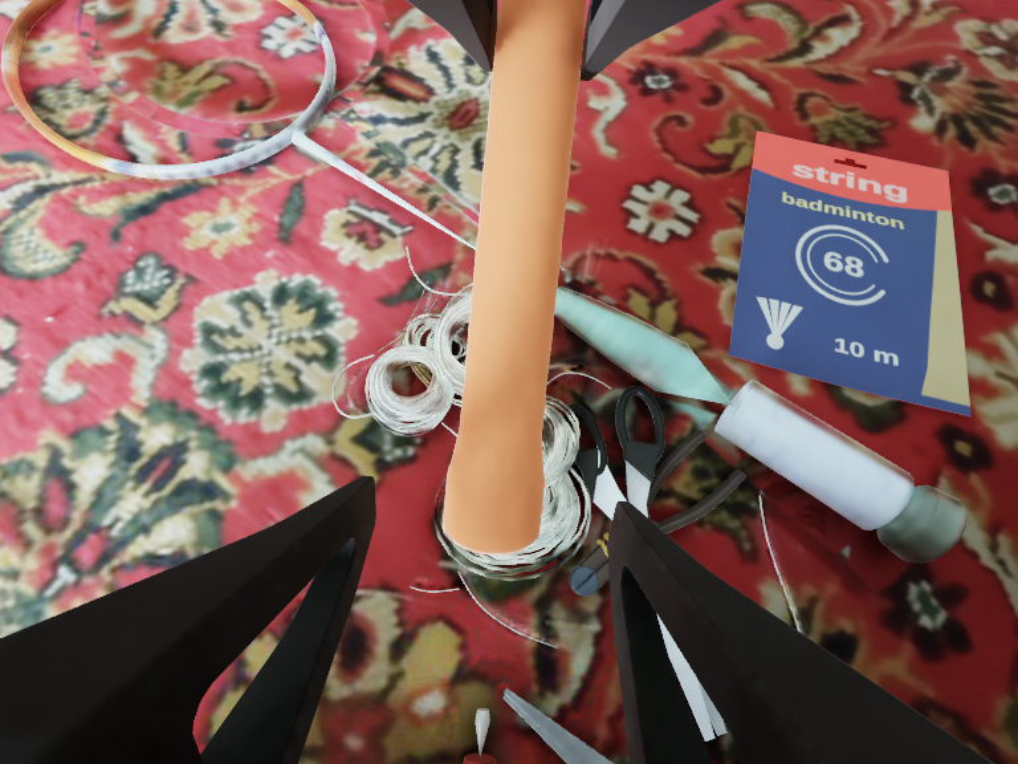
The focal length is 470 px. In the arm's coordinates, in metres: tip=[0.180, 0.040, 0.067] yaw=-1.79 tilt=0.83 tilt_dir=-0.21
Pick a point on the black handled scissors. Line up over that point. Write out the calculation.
Black handled scissors: pixel (636, 471)
Going straight down, the gripper lands at: (494, 513)
Offset right in the image: about 0.065 m
Offset up in the image: about 0.036 m
Image right, in the arm's axes = (cos(yaw), sin(yaw)) = (cos(-1.79), sin(-1.79)) = (-0.217, -0.976)
Image up, in the arm's axes = (-sin(yaw), cos(yaw)) = (0.976, -0.217)
Move = offset right * image right + offset up * image up = 0.065 * (-0.217, -0.976) + 0.036 * (0.976, -0.217) = (0.021, -0.071) m
Target = tip + move = (0.180, 0.040) + (0.021, -0.071) = (0.201, -0.031) m
Length of the move = sqrt(0.021^2 + (-0.071)^2) = 0.074 m
Lined up before the move (within 0.02 m)? 0.074 >= 0.02, so no
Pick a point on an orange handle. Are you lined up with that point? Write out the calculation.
Orange handle: pixel (522, 161)
Going straight down, the gripper lands at: (494, 513)
Offset right in the image: about -0.001 m
Offset up in the image: about 0.083 m
Image right, in the arm's axes = (cos(yaw), sin(yaw)) = (cos(-1.79), sin(-1.79)) = (-0.217, -0.976)
Image up, in the arm's axes = (-sin(yaw), cos(yaw)) = (0.976, -0.217)
Move = offset right * image right + offset up * image up = -0.001 * (-0.217, -0.976) + 0.083 * (0.976, -0.217) = (0.081, -0.017) m
Target = tip + move = (0.180, 0.040) + (0.081, -0.017) = (0.261, 0.023) m
Length of the move = sqrt(0.081^2 + (-0.017)^2) = 0.083 m
Lined up (within 0.02 m)? 0.083 >= 0.02, so no
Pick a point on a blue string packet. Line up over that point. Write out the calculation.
Blue string packet: pixel (884, 315)
Going straight down, the gripper lands at: (494, 513)
Offset right in the image: about 0.210 m
Offset up in the image: about 0.142 m
Image right, in the arm's axes = (cos(yaw), sin(yaw)) = (cos(-1.79), sin(-1.79)) = (-0.217, -0.976)
Image up, in the arm's axes = (-sin(yaw), cos(yaw)) = (0.976, -0.217)
Move = offset right * image right + offset up * image up = 0.210 * (-0.217, -0.976) + 0.142 * (0.976, -0.217) = (0.093, -0.236) m
Target = tip + move = (0.180, 0.040) + (0.093, -0.236) = (0.273, -0.196) m
Length of the move = sqrt(0.093^2 + (-0.236)^2) = 0.254 m
Lined up before the move (within 0.02 m)? 0.254 >= 0.02, so no
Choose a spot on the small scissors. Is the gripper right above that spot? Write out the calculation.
Small scissors: pixel (573, 748)
Going straight down, the gripper lands at: (494, 513)
Offset right in the image: about 0.040 m
Offset up in the image: about -0.078 m
Image right, in the arm's axes = (cos(yaw), sin(yaw)) = (cos(-1.79), sin(-1.79)) = (-0.217, -0.976)
Image up, in the arm's axes = (-sin(yaw), cos(yaw)) = (0.976, -0.217)
Move = offset right * image right + offset up * image up = 0.040 * (-0.217, -0.976) + (-0.078) * (0.976, -0.217) = (-0.085, -0.022) m
Target = tip + move = (0.180, 0.040) + (-0.085, -0.022) = (0.095, 0.018) m
Length of the move = sqrt((-0.085)^2 + (-0.022)^2) = 0.088 m
Lined up (within 0.02 m)? 0.088 >= 0.02, so no
